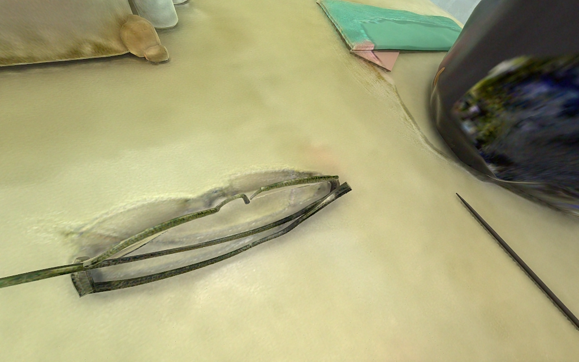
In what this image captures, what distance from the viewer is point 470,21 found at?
163 millimetres

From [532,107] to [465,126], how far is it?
0.030 meters

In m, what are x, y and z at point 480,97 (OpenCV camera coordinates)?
(0.137, -0.060, 0.124)

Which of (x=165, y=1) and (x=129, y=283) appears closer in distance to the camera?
(x=129, y=283)

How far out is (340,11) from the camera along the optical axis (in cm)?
22.7

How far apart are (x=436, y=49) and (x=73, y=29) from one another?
0.366 metres

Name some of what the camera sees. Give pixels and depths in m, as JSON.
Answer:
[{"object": "green cloth", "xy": [372, 29], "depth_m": 0.216}, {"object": "eyeglasses", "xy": [76, 273], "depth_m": 0.072}, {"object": "pink paper", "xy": [384, 59], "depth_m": 0.203}, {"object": "thin dark rod", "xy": [501, 241], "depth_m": 0.121}]

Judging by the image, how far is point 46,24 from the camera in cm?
10.5

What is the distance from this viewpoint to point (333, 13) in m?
0.224

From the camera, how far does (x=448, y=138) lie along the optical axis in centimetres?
15.1

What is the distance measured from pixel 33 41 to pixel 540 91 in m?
0.312

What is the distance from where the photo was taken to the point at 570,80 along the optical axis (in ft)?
0.316

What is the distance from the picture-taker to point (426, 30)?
0.248 m

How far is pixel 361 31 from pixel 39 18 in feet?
0.894

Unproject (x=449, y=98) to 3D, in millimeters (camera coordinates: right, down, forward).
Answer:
(132, -68, 143)

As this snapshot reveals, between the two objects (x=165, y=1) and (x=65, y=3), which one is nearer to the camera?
(x=65, y=3)

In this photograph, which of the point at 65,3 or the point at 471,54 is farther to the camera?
the point at 471,54

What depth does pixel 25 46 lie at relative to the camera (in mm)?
108
